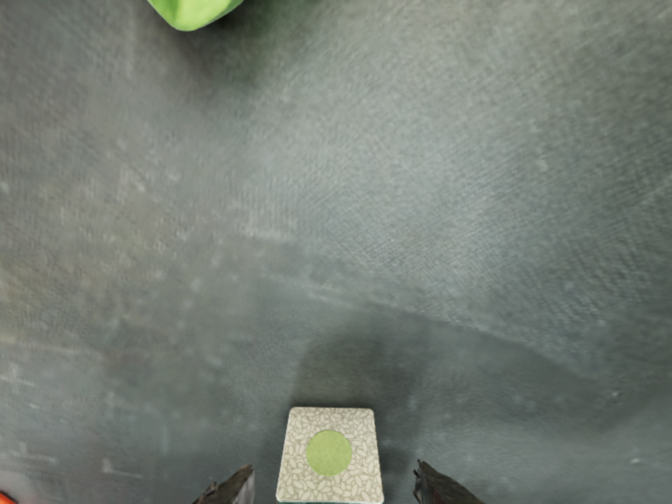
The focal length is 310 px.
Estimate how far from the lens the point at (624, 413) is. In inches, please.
5.3 inches

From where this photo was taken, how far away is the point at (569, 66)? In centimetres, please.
8.1 centimetres

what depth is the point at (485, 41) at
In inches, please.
3.1 inches

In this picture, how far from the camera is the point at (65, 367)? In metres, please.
0.126 metres

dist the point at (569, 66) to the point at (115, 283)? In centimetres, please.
15.6 centimetres

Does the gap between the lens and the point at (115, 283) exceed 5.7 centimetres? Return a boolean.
True

